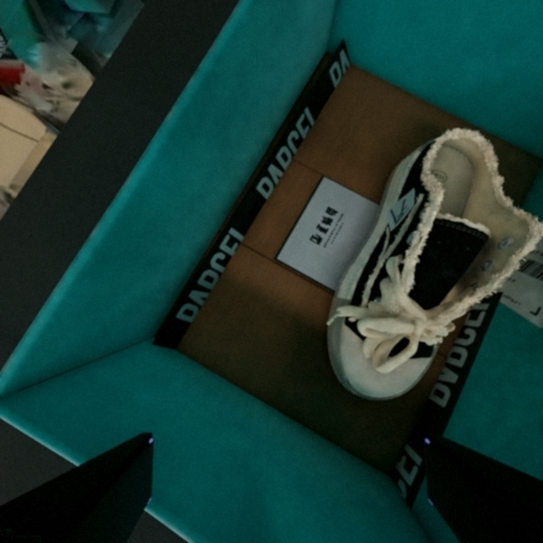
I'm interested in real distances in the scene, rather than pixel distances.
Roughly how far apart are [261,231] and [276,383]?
166mm

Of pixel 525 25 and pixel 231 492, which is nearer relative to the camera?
pixel 231 492

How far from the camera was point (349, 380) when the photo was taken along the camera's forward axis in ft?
0.66

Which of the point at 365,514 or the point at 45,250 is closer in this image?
the point at 365,514

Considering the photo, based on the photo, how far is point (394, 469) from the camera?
0.766 feet

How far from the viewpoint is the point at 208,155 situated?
161 mm

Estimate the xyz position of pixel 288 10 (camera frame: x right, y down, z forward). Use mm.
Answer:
(12, -183, 161)

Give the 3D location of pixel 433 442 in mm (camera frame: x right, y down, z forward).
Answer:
(48, 51, 68)

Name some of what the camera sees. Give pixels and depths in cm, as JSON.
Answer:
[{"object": "white paper card", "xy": [325, 243], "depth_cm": 25.5}]

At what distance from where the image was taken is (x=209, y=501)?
0.367 feet

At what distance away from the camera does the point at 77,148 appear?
0.896 feet

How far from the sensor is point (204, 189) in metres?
0.18

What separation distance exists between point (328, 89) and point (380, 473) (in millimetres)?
419

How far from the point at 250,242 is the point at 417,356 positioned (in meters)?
0.19

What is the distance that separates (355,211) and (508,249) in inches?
5.19

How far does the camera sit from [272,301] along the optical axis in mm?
251

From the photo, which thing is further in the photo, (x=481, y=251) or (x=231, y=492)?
(x=481, y=251)

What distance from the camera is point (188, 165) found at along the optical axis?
0.477 ft
